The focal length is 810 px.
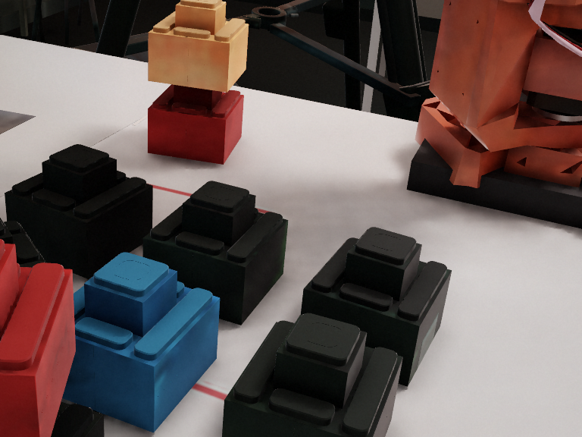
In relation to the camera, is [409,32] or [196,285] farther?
[409,32]

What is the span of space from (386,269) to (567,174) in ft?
0.42

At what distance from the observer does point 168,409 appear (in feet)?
0.63

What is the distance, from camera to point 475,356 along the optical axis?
0.737ft

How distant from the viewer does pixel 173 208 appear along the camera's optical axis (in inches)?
11.34

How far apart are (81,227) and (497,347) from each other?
125 mm

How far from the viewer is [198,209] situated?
0.742 ft

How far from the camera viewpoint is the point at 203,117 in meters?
0.32

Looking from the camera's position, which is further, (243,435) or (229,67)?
(229,67)

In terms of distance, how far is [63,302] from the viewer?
14.6 cm

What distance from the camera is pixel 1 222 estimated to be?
0.672 ft

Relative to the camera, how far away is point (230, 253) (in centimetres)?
22.0

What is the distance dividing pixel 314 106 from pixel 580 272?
0.553 feet

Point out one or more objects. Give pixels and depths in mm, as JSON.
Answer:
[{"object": "yellow block", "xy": [189, 42], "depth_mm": 304}, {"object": "red block", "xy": [206, 129], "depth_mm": 318}]

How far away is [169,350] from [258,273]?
0.05m

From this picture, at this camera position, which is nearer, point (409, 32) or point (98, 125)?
point (98, 125)

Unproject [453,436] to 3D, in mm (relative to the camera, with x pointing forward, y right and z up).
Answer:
(195, 39, -53)

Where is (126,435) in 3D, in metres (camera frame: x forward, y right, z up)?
(0.186, -0.038, -0.050)
